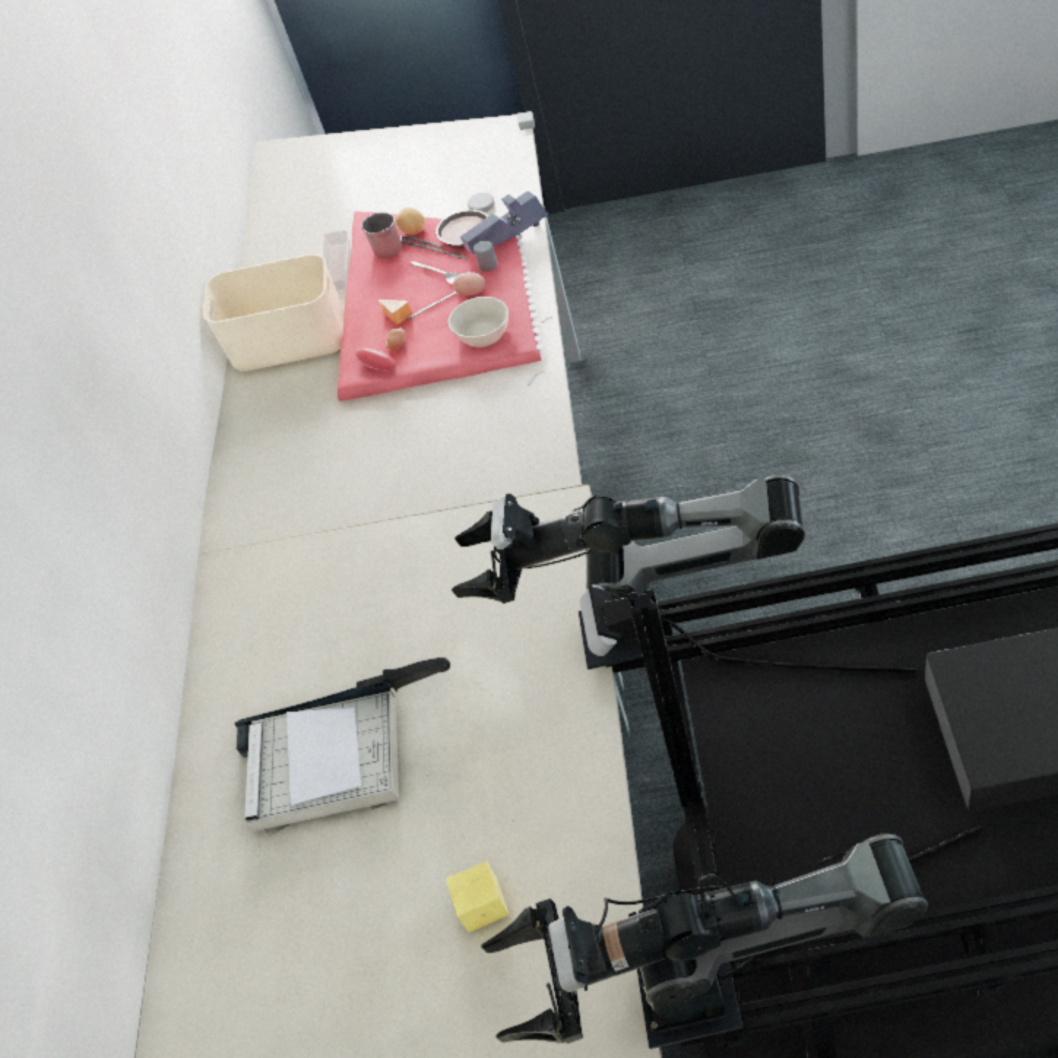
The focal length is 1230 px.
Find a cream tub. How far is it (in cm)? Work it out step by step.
Location: (284, 316)
Edges: (210, 326), (339, 299)
Apparent size = sqrt((339 - 210)**2 + (326 - 299)**2) = 132 px
Real size ~ 25.1 cm
Distance = focal length * real size / apparent size = 1230 * 25.1 / 132 = 233.9 cm
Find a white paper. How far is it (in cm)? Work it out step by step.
Location: (320, 766)
Edges: (289, 758), (357, 753)
Apparent size = sqrt((357 - 289)**2 + (758 - 753)**2) = 68 px
Real size ~ 10.6 cm
Distance = focal length * real size / apparent size = 1230 * 10.6 / 68 = 191.7 cm
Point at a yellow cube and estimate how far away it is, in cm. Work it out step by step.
Location: (482, 896)
Edges: (465, 869), (488, 923)
Apparent size = sqrt((488 - 465)**2 + (923 - 869)**2) = 59 px
Real size ~ 8.1 cm
Distance = focal length * real size / apparent size = 1230 * 8.1 / 59 = 168.9 cm
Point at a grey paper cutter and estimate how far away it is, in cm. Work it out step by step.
Location: (269, 744)
Edges: (247, 779), (397, 747)
Apparent size = sqrt((397 - 247)**2 + (779 - 747)**2) = 153 px
Real size ~ 22.6 cm
Distance = focal length * real size / apparent size = 1230 * 22.6 / 153 = 181.7 cm
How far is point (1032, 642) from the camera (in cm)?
181.8
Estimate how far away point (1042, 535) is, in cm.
200.0
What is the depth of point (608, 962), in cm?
139.3
